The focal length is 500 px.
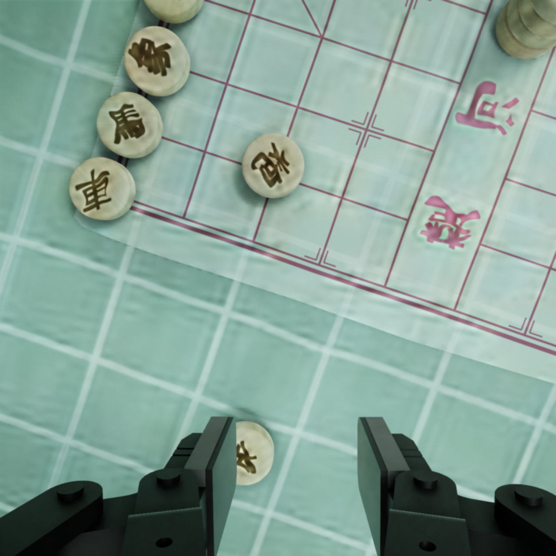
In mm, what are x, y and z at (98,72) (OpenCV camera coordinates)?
(-75, -86, 211)

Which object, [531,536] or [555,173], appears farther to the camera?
[555,173]

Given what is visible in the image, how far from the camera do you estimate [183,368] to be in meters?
0.219

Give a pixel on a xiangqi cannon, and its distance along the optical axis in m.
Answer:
(275, 162), 0.199 m

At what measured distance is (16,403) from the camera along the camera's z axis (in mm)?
223

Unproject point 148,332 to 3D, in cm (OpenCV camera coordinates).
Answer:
(-5.6, 2.4, 21.9)

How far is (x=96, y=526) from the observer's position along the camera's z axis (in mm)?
98

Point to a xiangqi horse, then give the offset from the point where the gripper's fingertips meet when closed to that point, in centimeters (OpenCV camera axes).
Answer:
[123,129], offset (-6.7, -11.0, 5.6)

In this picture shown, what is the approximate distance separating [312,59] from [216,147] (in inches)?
2.10

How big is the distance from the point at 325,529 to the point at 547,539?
0.156 metres

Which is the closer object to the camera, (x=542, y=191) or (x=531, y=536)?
(x=531, y=536)

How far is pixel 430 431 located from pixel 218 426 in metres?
0.117

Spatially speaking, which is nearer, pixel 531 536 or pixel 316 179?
pixel 531 536

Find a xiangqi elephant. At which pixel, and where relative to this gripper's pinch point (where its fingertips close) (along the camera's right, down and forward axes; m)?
(167,74), offset (-0.049, -0.131, 0.054)

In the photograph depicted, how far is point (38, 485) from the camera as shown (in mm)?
226

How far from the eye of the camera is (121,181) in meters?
0.201

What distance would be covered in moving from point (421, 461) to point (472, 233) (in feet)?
0.381

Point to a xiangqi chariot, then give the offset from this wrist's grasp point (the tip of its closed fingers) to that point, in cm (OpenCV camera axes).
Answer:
(114,186), offset (-7.1, -8.8, 5.8)

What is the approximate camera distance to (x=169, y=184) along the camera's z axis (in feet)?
0.697

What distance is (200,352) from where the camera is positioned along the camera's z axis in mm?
219

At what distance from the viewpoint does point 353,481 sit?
0.221 metres
